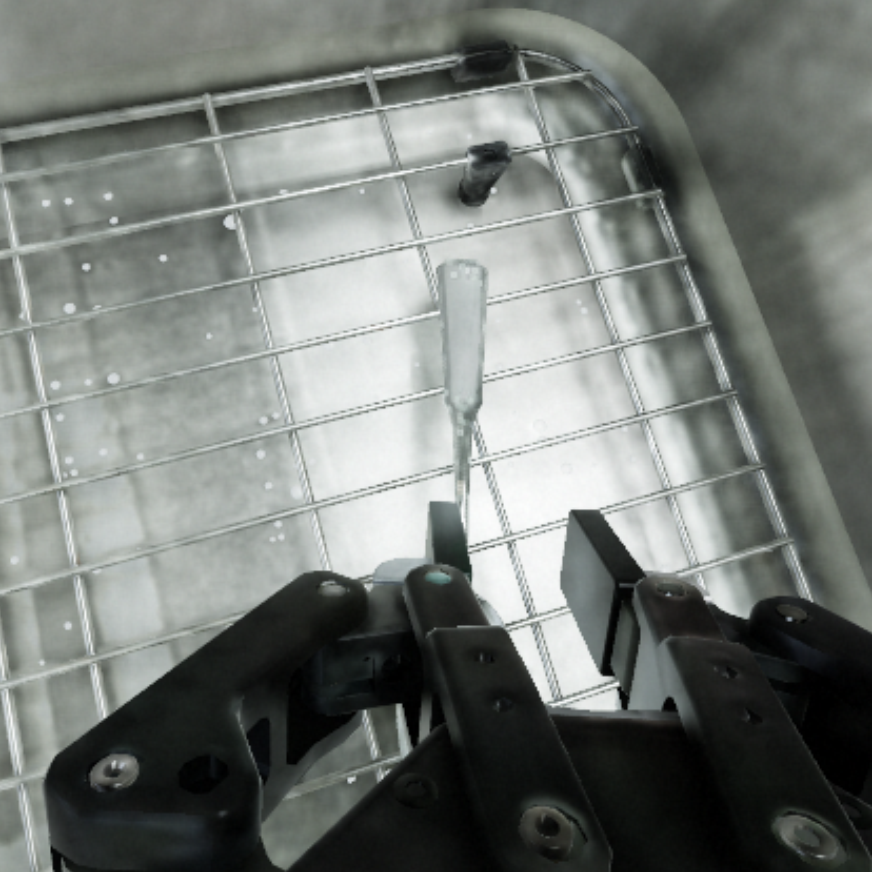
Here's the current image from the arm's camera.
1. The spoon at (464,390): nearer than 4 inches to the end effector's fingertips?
Yes
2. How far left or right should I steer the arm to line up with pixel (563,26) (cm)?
3.6 centimetres to the right
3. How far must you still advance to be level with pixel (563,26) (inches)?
~5.9 inches
